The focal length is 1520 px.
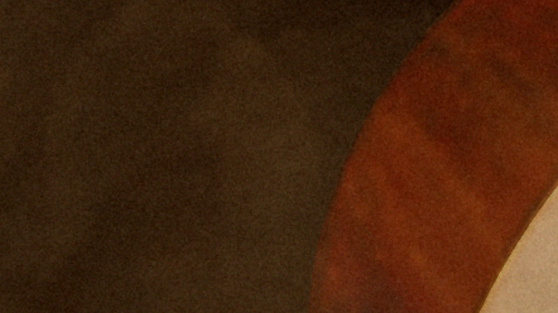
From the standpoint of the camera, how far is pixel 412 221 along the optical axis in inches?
6.41

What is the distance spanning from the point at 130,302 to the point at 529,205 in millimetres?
142

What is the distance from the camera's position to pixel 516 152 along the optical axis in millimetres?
149

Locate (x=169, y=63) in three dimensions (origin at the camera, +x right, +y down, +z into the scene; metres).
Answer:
(-0.019, -0.016, 0.262)

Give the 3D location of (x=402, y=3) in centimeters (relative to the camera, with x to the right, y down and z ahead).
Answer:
(2.1, -2.7, 26.5)

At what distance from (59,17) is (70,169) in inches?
1.07

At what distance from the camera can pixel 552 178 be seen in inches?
5.56

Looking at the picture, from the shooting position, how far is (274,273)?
0.904 feet

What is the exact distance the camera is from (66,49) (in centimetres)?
25.8

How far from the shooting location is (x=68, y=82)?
0.260 meters

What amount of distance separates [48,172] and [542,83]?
129 millimetres

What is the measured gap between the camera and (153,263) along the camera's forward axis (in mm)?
272

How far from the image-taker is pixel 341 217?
0.598 ft

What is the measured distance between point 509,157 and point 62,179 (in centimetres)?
13.0

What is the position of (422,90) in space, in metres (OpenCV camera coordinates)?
(0.016, -0.008, 0.175)

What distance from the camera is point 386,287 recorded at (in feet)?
0.538
